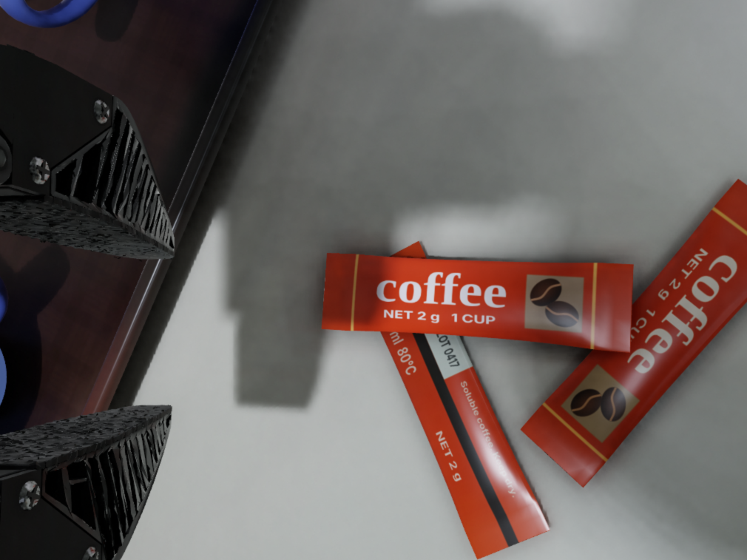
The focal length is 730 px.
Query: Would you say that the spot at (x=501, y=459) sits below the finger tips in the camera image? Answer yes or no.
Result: Yes
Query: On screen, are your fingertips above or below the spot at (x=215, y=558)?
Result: Above
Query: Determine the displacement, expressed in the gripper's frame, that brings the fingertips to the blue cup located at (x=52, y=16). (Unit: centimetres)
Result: Left: 5.4 centimetres, up: 10.3 centimetres and forward: 3.2 centimetres
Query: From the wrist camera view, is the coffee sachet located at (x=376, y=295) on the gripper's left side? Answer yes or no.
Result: No
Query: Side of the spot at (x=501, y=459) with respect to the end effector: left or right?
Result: Right
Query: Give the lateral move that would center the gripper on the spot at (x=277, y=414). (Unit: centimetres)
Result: Right: 1.5 centimetres
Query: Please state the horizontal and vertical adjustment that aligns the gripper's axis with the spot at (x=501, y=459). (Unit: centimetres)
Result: Right: 9.1 centimetres and down: 3.9 centimetres
